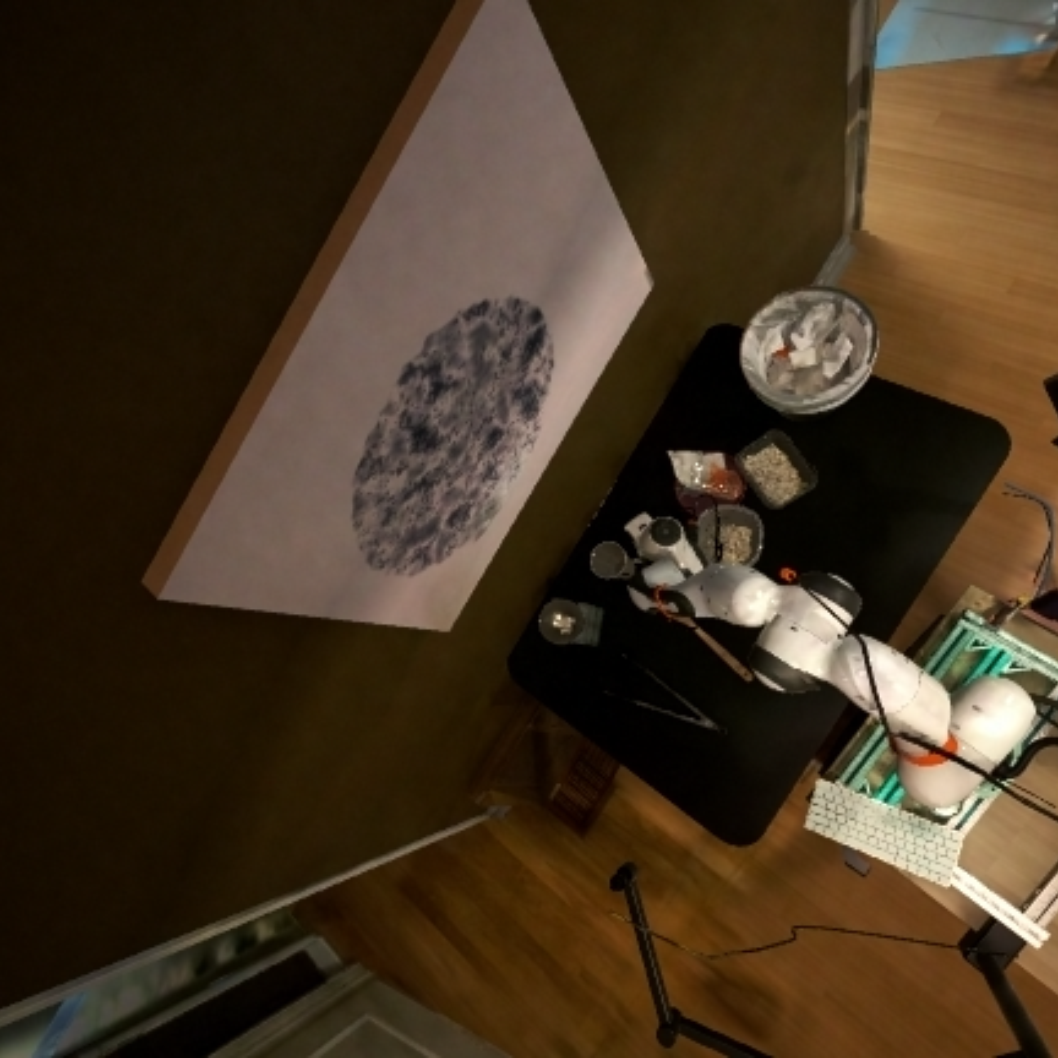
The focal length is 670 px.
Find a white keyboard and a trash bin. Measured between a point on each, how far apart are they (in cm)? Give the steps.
White keyboard: pixel (841, 804), depth ≈ 149.0 cm
Trash bin: pixel (772, 319), depth ≈ 160.5 cm
Difference across the image ≈ 111.4 cm
Depth difference = 160.5 − 149.0 = 11.5 cm
Total distance = √(difference across the image² + depth difference²) = √(111.4² + 11.5²) = 112.0 cm
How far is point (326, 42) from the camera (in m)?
0.735
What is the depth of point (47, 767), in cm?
93.3
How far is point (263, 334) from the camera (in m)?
0.853
